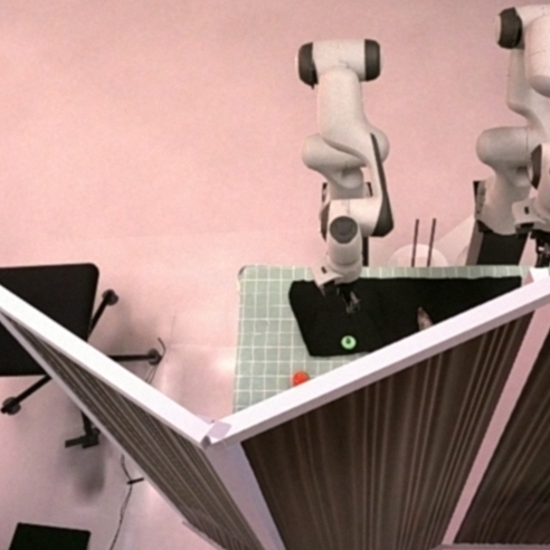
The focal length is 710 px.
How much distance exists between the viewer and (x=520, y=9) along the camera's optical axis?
5.782 feet

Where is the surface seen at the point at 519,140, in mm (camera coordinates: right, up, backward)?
(669, 369, -1919)

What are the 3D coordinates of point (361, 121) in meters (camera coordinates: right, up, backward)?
(0.209, 0.370, -1.691)

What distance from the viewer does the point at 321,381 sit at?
2.915ft

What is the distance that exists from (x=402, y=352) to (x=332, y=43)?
41.68 inches

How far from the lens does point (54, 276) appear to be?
2.614 meters

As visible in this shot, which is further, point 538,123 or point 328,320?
point 328,320

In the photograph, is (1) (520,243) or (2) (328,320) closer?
(2) (328,320)

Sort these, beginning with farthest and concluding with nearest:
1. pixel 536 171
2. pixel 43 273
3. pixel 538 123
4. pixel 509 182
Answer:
pixel 43 273 → pixel 509 182 → pixel 538 123 → pixel 536 171

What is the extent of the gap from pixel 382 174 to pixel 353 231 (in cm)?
17.0

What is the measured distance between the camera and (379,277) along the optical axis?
7.163ft

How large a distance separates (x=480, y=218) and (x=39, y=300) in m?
1.563

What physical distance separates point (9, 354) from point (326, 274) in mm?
1280

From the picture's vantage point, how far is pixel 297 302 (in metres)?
2.164

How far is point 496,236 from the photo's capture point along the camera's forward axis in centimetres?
223.0

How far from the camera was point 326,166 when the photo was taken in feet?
6.599

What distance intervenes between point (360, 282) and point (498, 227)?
470 millimetres

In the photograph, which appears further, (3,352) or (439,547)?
(3,352)

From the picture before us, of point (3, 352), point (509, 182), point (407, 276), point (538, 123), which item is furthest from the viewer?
point (3, 352)

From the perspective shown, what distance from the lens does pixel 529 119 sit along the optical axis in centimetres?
191.5

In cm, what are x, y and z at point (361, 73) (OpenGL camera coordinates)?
(21.3, 49.5, -172.1)

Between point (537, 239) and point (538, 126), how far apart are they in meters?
0.351

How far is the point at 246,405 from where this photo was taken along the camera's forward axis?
2012 millimetres
